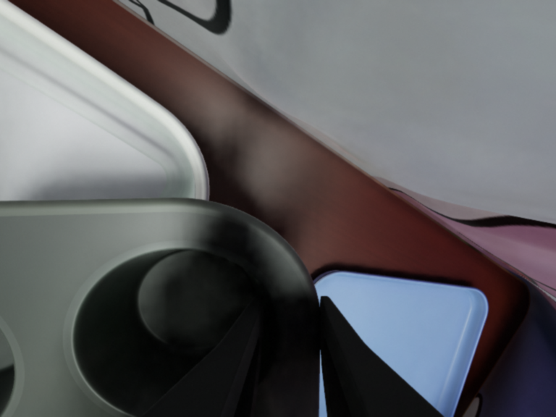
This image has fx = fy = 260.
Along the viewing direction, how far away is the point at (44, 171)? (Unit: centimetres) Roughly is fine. 20 cm or so.
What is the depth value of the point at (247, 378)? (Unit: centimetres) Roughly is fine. The camera is 9 cm from the point at (247, 378).
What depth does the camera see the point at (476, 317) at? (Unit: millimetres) About 289 mm from the camera.
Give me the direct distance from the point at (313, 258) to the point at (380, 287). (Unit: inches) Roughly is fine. I'd say 3 in.
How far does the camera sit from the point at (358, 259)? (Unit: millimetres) Around 259 mm.
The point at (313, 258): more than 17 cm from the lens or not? Yes.
